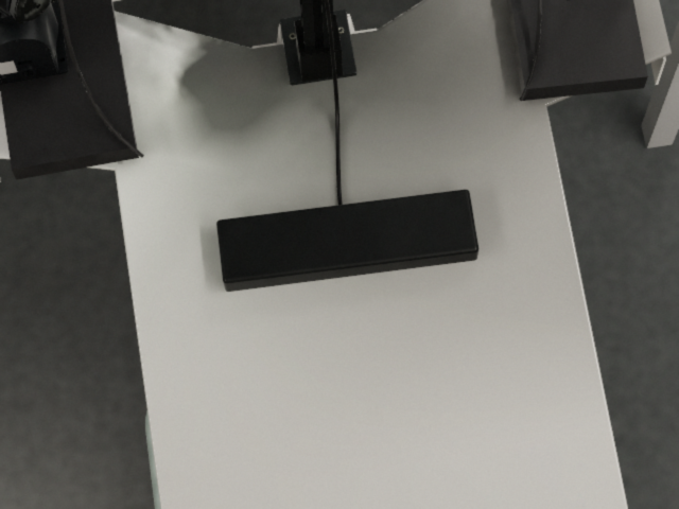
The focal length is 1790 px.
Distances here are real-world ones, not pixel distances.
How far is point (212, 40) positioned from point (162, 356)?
349 millimetres

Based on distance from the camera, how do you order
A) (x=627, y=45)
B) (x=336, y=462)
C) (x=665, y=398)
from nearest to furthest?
(x=336, y=462)
(x=627, y=45)
(x=665, y=398)

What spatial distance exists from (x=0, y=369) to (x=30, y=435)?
10.7 centimetres

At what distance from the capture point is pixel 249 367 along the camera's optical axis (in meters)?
1.754

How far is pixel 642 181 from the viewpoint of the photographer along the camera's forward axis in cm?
261.6

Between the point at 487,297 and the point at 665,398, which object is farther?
the point at 665,398

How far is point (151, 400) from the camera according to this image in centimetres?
174.5

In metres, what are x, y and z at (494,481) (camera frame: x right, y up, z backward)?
(0.149, -0.218, -1.708)

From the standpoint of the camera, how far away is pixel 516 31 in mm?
1841

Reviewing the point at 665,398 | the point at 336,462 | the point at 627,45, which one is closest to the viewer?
the point at 336,462

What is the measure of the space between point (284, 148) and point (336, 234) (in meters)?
0.122

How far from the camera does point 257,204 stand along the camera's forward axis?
1813 millimetres

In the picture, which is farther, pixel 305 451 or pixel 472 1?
pixel 472 1

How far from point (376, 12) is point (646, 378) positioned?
692 millimetres

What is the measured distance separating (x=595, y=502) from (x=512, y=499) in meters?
0.078

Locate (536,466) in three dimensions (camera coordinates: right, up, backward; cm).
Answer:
(18.9, -20.3, -171.2)

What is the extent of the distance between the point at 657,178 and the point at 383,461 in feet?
3.419

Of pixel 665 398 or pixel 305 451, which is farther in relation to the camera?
pixel 665 398

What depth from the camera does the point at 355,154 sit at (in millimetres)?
1830

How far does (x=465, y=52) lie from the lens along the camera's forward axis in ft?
6.123

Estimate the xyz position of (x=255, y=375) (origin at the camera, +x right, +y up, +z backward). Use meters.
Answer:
(-0.083, -0.119, -1.750)

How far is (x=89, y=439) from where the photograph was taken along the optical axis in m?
2.486

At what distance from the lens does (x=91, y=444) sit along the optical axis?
97.77 inches
